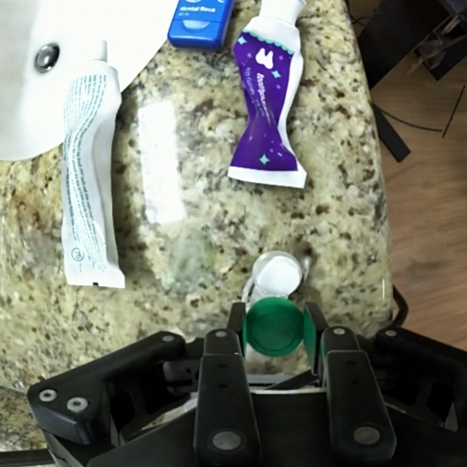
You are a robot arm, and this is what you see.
how far ahead along the gripper direction is the white tube at (93, 260)
0.7 inches
lateral offset of the white tube at (93, 260) from the gripper fingers?
a) 4.4 inches left b) 4.4 inches right
a
